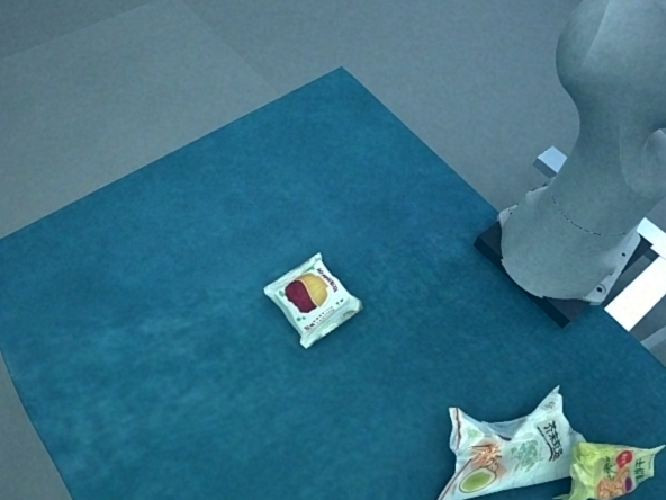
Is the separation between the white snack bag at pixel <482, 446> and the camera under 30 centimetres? no
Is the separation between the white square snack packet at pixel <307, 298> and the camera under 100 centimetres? yes
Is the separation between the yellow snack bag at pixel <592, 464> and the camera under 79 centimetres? yes
